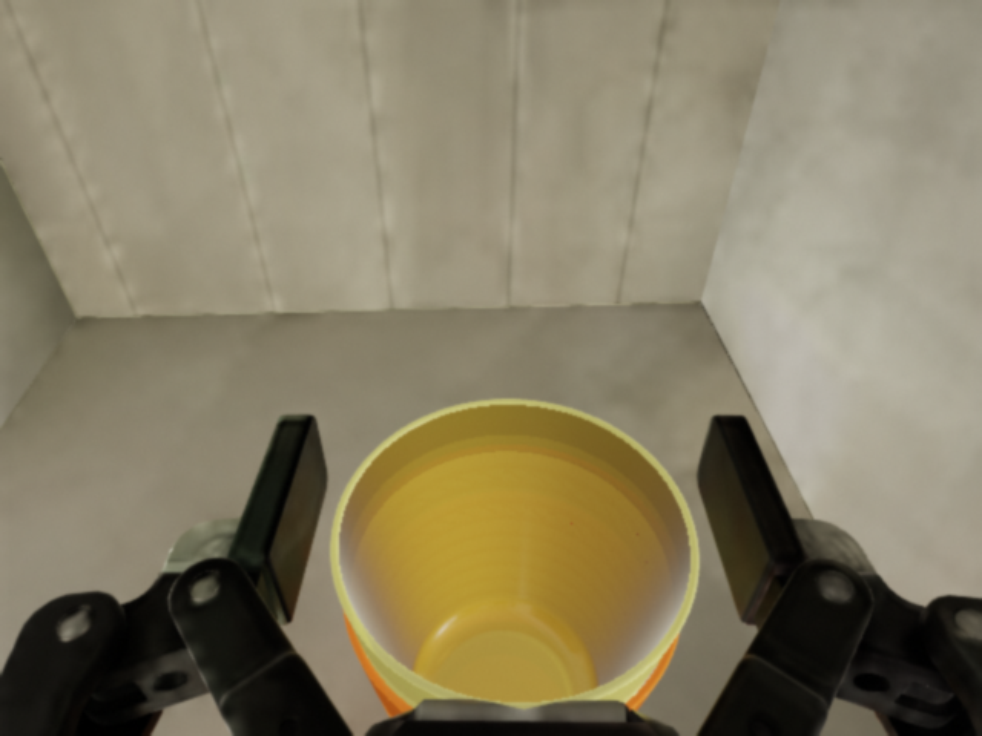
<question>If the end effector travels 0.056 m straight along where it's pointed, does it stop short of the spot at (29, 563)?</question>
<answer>Nope.</answer>
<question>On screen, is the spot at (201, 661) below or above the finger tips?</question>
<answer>The spot at (201, 661) appears below the finger tips in the photo.</answer>
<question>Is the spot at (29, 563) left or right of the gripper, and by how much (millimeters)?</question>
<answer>176 mm to the left to line up with the spot at (29, 563).</answer>
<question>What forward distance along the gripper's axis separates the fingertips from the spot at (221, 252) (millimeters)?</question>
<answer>Approximately 186 mm.</answer>
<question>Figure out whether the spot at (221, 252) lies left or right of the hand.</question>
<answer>The answer is left.</answer>
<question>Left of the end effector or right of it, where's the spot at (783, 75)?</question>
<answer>Right!</answer>
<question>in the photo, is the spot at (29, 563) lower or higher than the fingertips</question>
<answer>The spot at (29, 563) is lower in the photo.</answer>
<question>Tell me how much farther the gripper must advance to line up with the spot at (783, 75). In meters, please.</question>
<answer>0.18 m.</answer>
